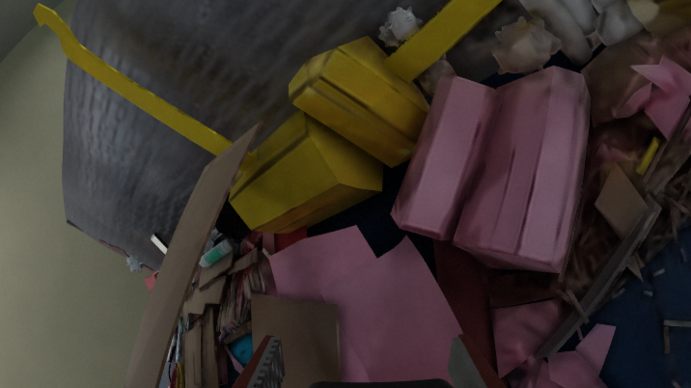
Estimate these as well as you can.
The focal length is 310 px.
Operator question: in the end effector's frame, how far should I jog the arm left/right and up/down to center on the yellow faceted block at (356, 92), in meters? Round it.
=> 0.01 left, then 0.14 up
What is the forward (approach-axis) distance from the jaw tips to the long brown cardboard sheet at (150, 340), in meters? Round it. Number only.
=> 0.09
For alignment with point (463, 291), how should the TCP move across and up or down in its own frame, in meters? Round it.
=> 0.09 right, then 0.03 down
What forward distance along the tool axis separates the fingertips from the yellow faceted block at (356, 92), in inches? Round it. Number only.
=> 6
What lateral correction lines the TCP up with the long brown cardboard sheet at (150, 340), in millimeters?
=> 188 left
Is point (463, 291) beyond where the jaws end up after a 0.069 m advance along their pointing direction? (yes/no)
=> Yes.
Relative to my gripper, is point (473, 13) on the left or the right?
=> right
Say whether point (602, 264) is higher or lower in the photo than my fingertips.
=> Higher.
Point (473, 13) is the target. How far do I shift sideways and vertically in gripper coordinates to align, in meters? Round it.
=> 0.10 right, then 0.21 up
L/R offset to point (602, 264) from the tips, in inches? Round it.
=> 7 right
